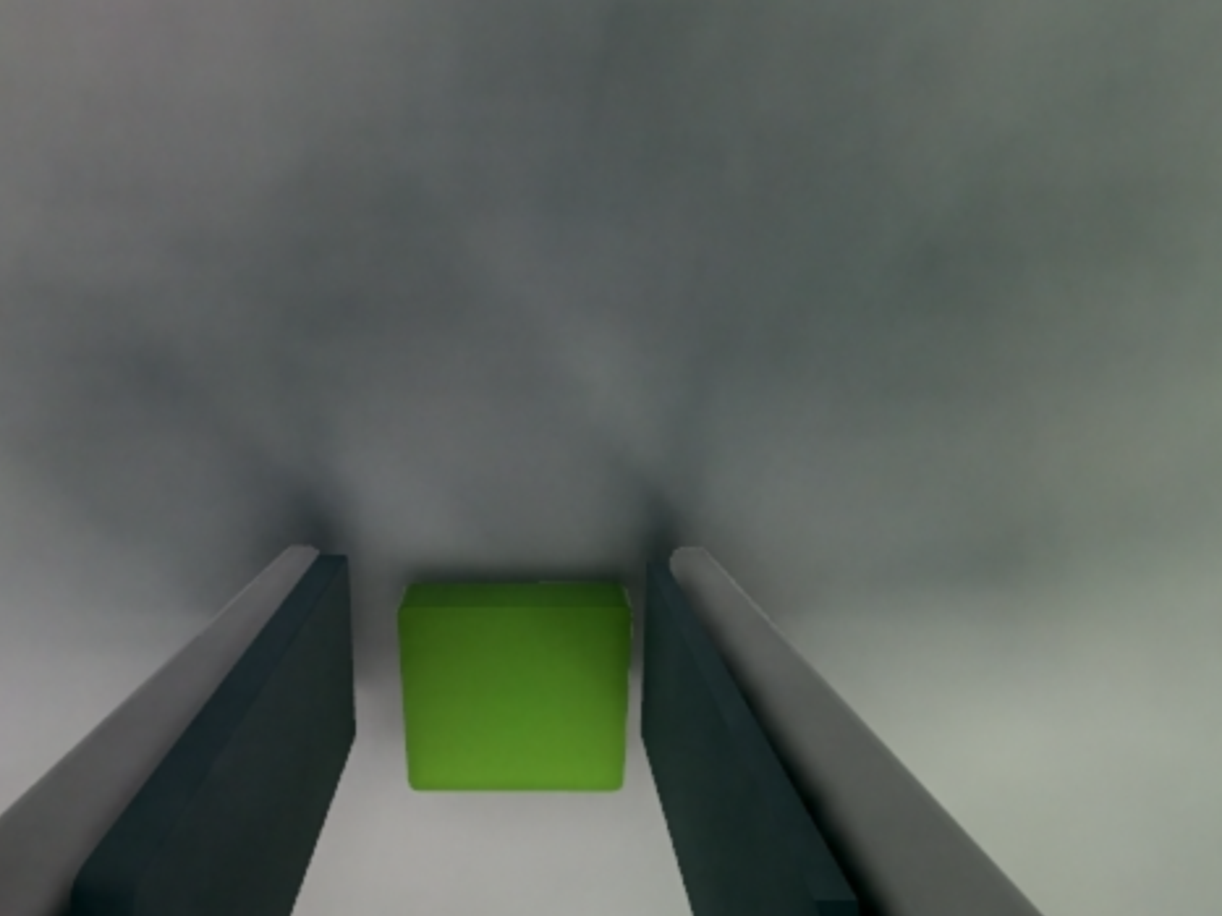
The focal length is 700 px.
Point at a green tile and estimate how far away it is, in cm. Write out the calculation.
Pixel: (469, 705)
Opposite edges: (403, 688), (628, 688)
Size in pixels = 628 − 403 = 225 px
Real size ≈ 2.5 cm
Distance from the camera = focal length × real size / size in pixels = 700 × 2.5 / 225 = 7.8 cm
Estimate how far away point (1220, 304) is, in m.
0.070
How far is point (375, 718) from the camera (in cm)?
8.7
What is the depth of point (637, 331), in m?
0.071
